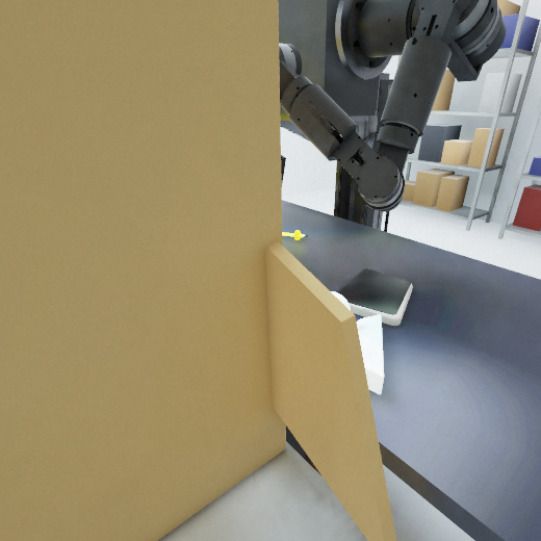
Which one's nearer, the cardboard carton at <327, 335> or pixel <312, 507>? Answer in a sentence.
The cardboard carton at <327, 335> and pixel <312, 507> differ in depth, and the closer of them is the cardboard carton at <327, 335>.
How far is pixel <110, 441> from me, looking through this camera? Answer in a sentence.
The distance between the lens and pixel <110, 441> is 11.3 inches.
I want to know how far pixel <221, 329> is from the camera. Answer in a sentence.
Looking through the camera, pixel <221, 329> is about 12.7 inches away.
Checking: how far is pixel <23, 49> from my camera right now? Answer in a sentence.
From where the picture was taken, pixel <23, 49> is about 7.8 inches away.
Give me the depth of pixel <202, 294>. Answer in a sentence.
The camera sees pixel <202, 294> at a depth of 11.8 inches.
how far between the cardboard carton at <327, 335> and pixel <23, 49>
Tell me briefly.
Straight-line distance, the cardboard carton at <327, 335> to pixel <23, 49>: 9.1 inches.
